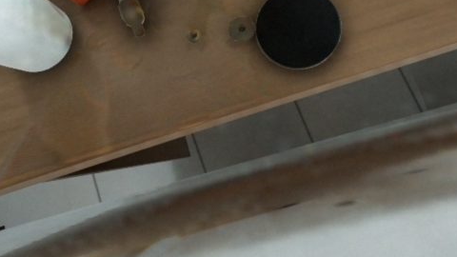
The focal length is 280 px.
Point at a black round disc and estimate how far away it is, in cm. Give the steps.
Location: (287, 16)
Edge pixels: (255, 28), (341, 28)
Size in pixels = 341 - 255 = 86 px
True size: about 3.9 cm
Depth = focal length * true size / size in pixels = 280 * 3.9 / 86 = 12.7 cm
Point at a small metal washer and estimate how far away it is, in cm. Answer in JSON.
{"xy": [235, 35], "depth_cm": 13.5}
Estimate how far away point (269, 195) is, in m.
0.206
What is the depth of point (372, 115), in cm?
89.5
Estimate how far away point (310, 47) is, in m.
0.127
